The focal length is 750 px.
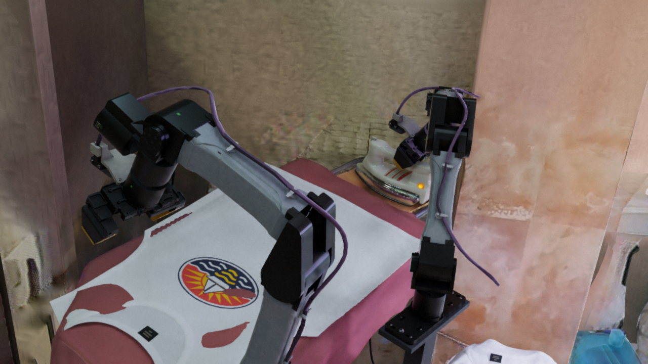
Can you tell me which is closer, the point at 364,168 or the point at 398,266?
the point at 398,266

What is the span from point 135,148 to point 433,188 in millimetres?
654

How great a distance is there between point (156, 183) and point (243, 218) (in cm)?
70.0

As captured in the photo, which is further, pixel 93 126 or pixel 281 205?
pixel 93 126

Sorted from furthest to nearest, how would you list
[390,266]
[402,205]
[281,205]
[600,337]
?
[600,337]
[402,205]
[390,266]
[281,205]

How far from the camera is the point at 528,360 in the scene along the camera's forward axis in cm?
198.9

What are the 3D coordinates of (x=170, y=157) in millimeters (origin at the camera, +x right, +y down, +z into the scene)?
(-204, -32, 999)

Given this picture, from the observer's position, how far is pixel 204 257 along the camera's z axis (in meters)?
1.618

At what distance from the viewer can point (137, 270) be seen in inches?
61.38

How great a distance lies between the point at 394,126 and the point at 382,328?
0.610m

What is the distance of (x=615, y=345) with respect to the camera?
7.074ft

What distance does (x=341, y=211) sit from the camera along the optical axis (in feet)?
5.975

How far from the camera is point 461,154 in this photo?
1.513 metres

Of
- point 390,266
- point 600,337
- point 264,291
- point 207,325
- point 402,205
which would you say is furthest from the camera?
point 600,337

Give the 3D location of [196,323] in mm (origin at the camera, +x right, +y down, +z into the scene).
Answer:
(-248, 275, 1452)

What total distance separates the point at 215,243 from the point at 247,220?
11.7 centimetres

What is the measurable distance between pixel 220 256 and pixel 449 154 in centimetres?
54.0

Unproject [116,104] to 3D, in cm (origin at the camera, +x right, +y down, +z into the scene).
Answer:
(-28.7, -10.6, 103.2)

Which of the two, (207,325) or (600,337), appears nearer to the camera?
(207,325)

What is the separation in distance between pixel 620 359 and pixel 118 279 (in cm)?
141.9

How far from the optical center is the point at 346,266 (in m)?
1.647

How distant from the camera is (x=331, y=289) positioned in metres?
1.577

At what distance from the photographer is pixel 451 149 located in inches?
59.55
